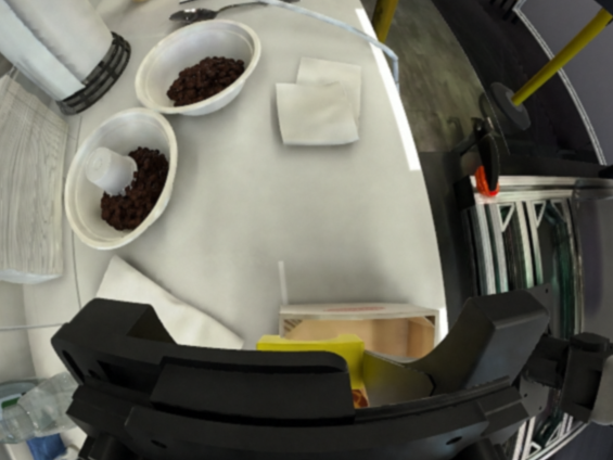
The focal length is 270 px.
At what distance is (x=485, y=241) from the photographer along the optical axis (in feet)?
0.900

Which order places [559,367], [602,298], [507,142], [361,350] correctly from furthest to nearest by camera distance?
[507,142] → [602,298] → [559,367] → [361,350]

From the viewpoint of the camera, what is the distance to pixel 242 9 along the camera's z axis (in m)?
0.330

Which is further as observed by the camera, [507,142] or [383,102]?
[507,142]

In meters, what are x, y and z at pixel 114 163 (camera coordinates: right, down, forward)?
(-0.192, -0.066, 0.217)

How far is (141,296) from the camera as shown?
0.233 m

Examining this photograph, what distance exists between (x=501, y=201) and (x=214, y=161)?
356 mm

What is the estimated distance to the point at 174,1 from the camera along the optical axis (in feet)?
1.114

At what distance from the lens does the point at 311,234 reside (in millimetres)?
269

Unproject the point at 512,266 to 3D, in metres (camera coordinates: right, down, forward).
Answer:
(0.286, 0.051, 0.297)

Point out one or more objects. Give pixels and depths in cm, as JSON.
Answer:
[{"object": "white bowl", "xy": [192, 41], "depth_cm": 27.5}, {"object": "white napkin", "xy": [314, 97], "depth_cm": 28.8}]

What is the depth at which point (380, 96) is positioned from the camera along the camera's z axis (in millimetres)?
301

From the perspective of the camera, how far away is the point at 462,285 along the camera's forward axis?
0.301 meters

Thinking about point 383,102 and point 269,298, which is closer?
point 269,298

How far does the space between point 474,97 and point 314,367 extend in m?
1.845

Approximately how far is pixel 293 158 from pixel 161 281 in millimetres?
195

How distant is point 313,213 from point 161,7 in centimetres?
50.2

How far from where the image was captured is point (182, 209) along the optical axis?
0.271 metres
